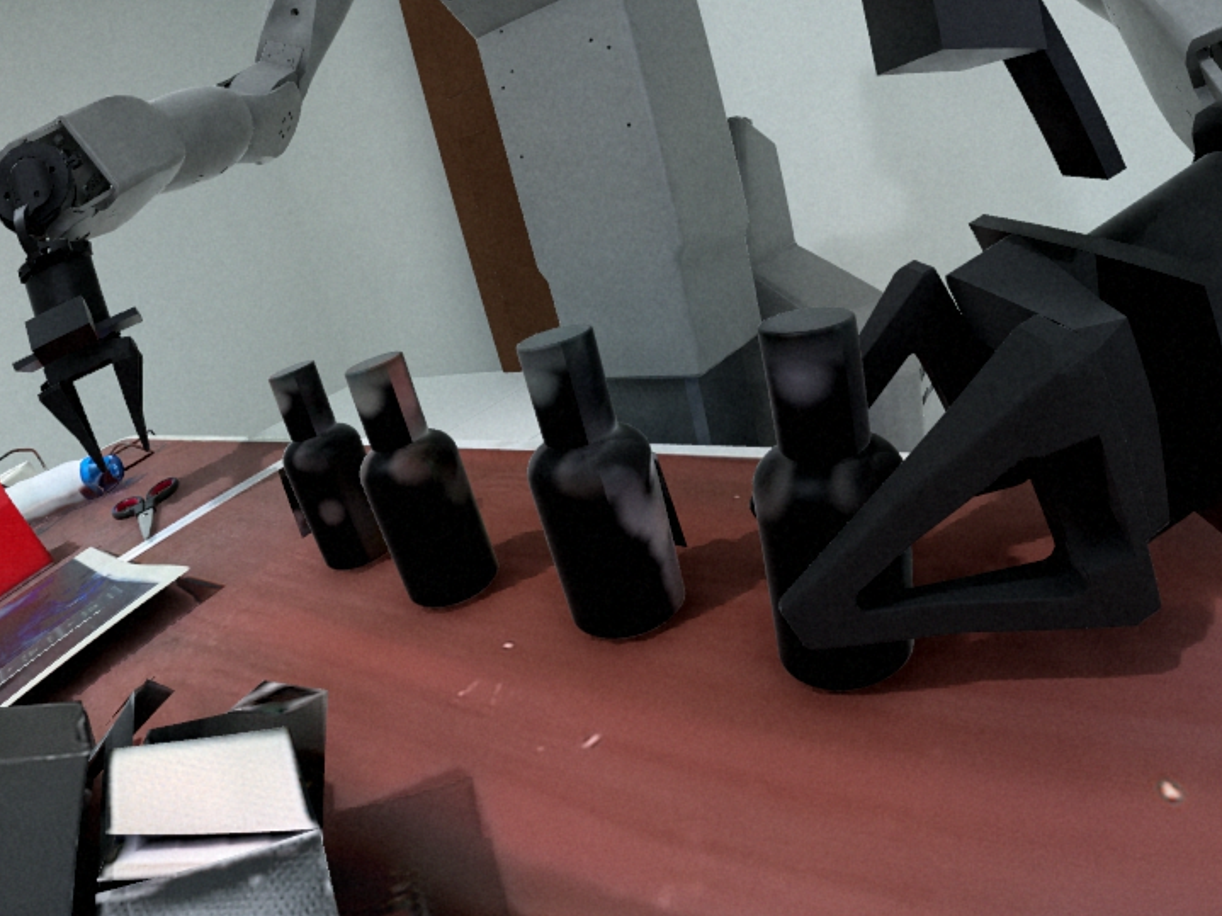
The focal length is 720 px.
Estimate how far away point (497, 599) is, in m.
0.244
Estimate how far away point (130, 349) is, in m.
0.424
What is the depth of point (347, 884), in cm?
14.0
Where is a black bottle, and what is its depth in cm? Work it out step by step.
Location: (631, 576)
Endpoints: (550, 552), (674, 511)
Apparent size = √((674 − 550)² + (552 − 511)²) = 131 px
True size ≈ 3.8 cm
Depth = focal length × true size / apparent size = 720 × 3.8 / 131 = 20.9 cm
